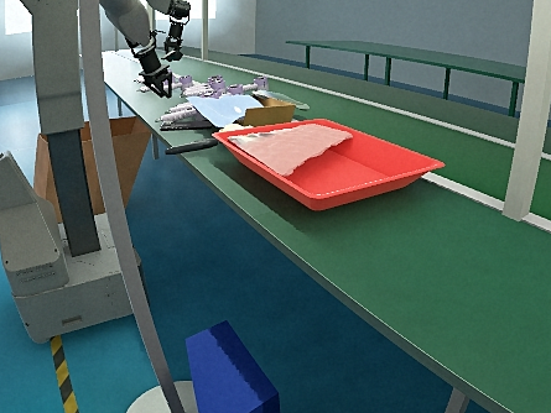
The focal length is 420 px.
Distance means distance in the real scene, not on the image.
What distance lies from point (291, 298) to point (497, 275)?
118.7 cm

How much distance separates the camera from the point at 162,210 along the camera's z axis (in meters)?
2.400

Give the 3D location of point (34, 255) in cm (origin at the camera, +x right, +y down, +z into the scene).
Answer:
(-80.5, 17.8, 124.2)

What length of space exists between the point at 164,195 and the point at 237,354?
188.6 centimetres

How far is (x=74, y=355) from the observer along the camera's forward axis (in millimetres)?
1350

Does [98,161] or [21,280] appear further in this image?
[21,280]

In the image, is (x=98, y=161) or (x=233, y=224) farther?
(x=233, y=224)

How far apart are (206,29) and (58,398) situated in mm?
2680

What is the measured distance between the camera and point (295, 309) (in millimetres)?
1616

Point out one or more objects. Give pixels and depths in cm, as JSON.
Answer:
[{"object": "pale blue sheet", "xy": [229, 106], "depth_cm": 133.6}, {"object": "red crate", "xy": [307, 155], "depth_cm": 87.9}]

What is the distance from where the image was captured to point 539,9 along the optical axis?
1.787ft

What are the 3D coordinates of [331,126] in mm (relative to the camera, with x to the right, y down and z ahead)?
(148, -213, 1100)

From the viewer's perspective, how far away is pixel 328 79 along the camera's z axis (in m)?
2.203

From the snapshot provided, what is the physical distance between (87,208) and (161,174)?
4.882 feet

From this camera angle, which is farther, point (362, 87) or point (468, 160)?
point (362, 87)

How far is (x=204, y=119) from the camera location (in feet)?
4.447

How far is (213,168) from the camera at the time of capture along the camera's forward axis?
3.168 feet

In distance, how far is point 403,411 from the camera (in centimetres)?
113.7
